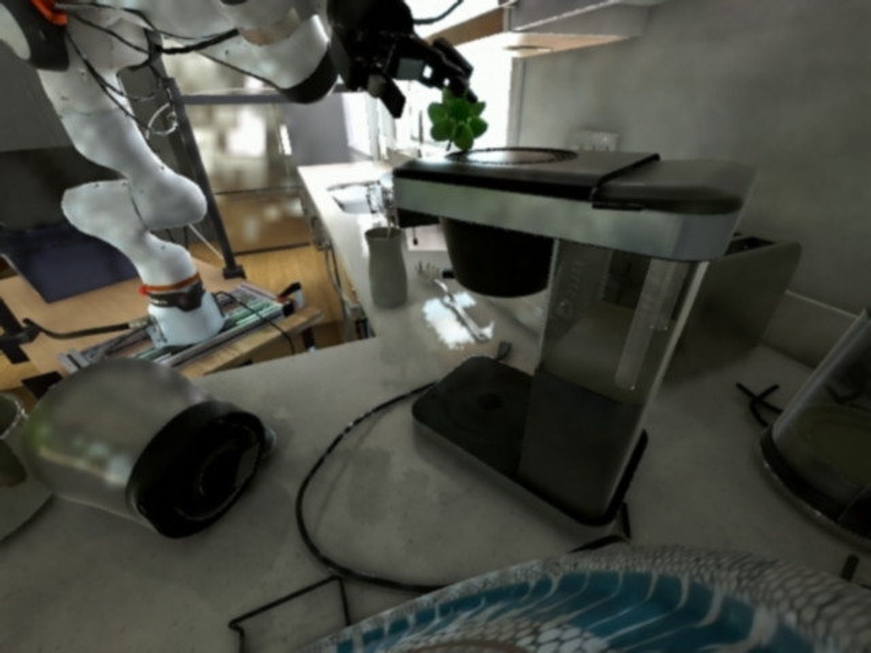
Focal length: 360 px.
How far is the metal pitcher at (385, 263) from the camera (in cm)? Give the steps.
True size: about 17.8 cm
Opposite edges: (382, 227), (390, 308)
Apparent size = sqrt((390 - 382)^2 + (308 - 227)^2) = 81 px
Distance = focal length * true size / apparent size = 360 * 17.8 / 81 = 79.1 cm
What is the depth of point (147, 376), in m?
0.391
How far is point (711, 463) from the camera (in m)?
0.449
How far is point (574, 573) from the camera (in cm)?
22.4
